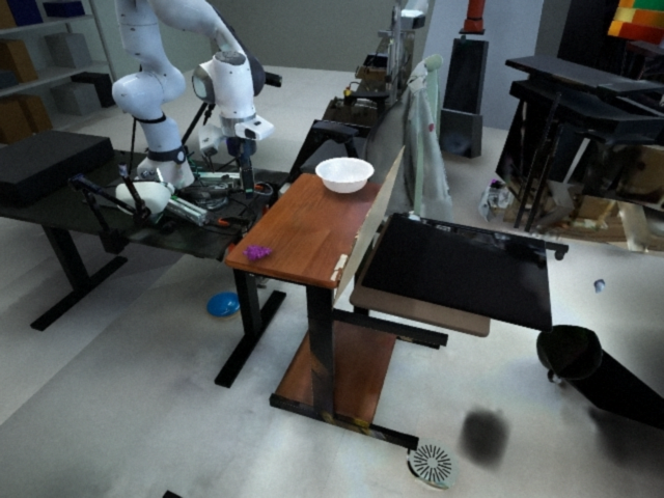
### Which is nearer to us in this shot, the white bowl seen at (348, 177) or the blue disc seen at (218, 309)? Reply in plain English.
The white bowl is in front.

### Say the depth of the thin beige panel seen at (359, 248). Reply in plain English.
Roughly 117 cm from the viewpoint.

### Farther one, the surface at (381, 108) or the surface at (415, 336)? Reply in plain English.
The farther one is the surface at (381, 108).

### Checking: how far is the surface at (370, 416) from my camera right now? Reply in plain English.
Roughly 153 cm.

### Please report the distance between the lens and the surface at (230, 366). Reply in plain English.
Estimated at 174 cm.

### How far is the surface at (223, 127) from me, looking through this camera? Reply in plain English.
I'd say 99 cm.

### Where along the depth axis is the surface at (203, 244), counting from the camera? Reply in plain English.
That's 131 cm.

